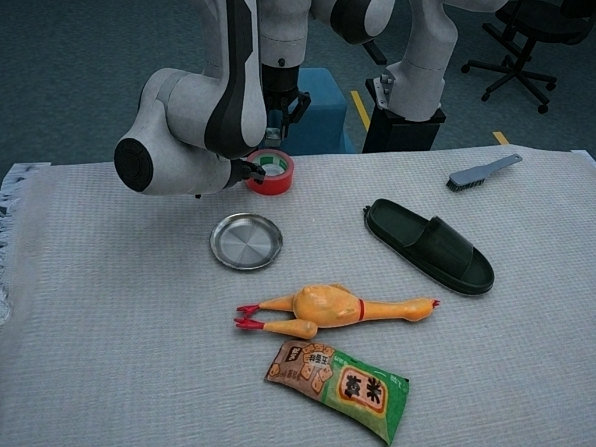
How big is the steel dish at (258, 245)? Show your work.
Actual span ≈ 13.7 cm
Opposite edges: (209, 241), (283, 241)
Span in the image = 283 - 209 = 74 px
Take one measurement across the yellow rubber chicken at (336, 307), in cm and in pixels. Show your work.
Actual span ≈ 7.1 cm
Opposite edges: (332, 284), (339, 325)
Span in the image = √((339 - 332)² + (325 - 284)²) = 42 px
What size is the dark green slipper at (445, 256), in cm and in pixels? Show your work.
Actual span ≈ 27.8 cm
Opposite edges: (374, 201), (489, 290)
Span in the image = √((489 - 374)² + (290 - 201)²) = 145 px
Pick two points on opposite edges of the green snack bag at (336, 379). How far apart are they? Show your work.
Actual span ≈ 20.1 cm
Opposite edges: (280, 349), (402, 414)
Span in the image = √((402 - 280)² + (414 - 349)²) = 138 px
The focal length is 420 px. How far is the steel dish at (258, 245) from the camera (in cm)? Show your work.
Depth = focal length × actual span / span in the image = 420 × 13.7 / 74 = 77.8 cm
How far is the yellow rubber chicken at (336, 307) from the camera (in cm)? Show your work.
Depth = focal length × actual span / span in the image = 420 × 7.1 / 42 = 71.0 cm
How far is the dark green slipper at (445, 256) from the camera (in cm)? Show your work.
Depth = focal length × actual span / span in the image = 420 × 27.8 / 145 = 80.5 cm
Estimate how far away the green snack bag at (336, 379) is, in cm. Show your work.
Depth = focal length × actual span / span in the image = 420 × 20.1 / 138 = 61.2 cm
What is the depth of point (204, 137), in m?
0.546
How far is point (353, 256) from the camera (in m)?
0.812
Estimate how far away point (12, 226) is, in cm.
77.4
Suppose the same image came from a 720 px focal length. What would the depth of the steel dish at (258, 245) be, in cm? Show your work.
Depth = focal length × actual span / span in the image = 720 × 13.7 / 74 = 133.3 cm
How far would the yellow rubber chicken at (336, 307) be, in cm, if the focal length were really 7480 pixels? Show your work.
Depth = focal length × actual span / span in the image = 7480 × 7.1 / 42 = 1264.5 cm
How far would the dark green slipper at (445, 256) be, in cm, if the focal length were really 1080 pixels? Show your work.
Depth = focal length × actual span / span in the image = 1080 × 27.8 / 145 = 207.1 cm
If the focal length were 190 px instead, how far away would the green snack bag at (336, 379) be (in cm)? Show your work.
Depth = focal length × actual span / span in the image = 190 × 20.1 / 138 = 27.7 cm
